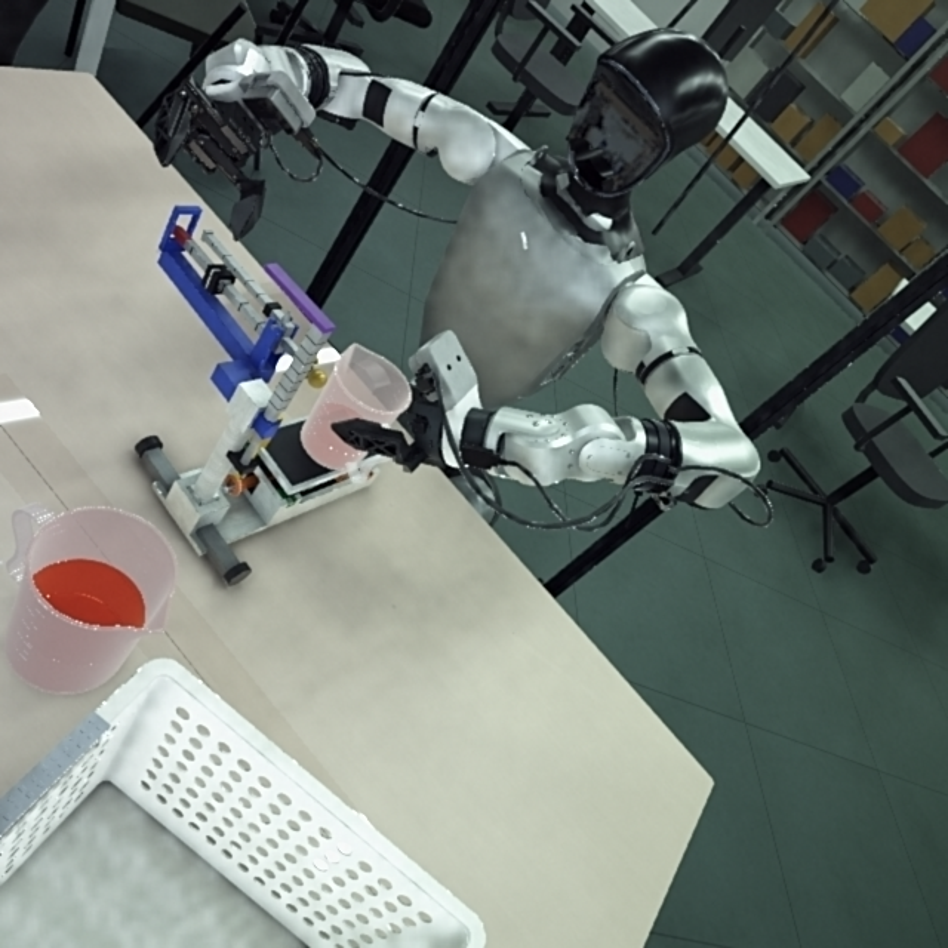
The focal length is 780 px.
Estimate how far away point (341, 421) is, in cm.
69.3
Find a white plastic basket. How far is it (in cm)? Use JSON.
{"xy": [91, 861], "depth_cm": 50.8}
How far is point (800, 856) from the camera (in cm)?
204.2
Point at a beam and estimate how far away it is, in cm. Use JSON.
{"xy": [276, 307], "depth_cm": 61.4}
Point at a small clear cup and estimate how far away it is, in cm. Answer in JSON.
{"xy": [376, 393], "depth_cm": 75.3}
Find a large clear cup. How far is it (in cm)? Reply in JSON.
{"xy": [79, 608], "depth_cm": 55.4}
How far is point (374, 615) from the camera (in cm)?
75.9
